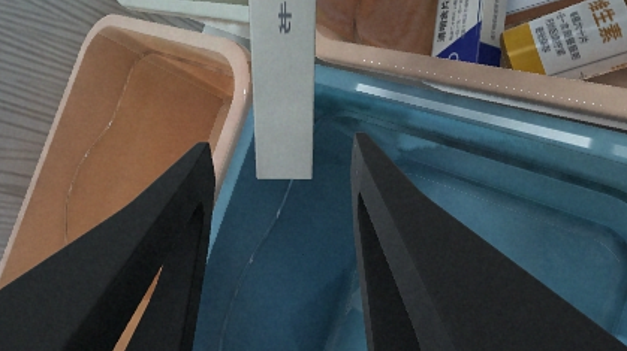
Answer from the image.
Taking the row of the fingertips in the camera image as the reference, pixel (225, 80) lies above it.
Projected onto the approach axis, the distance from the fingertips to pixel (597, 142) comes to 43 millimetres.
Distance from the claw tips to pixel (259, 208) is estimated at 185 millimetres.
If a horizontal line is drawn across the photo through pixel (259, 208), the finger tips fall above it.
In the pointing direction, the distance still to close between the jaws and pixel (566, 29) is 177 millimetres.
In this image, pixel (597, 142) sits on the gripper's right.
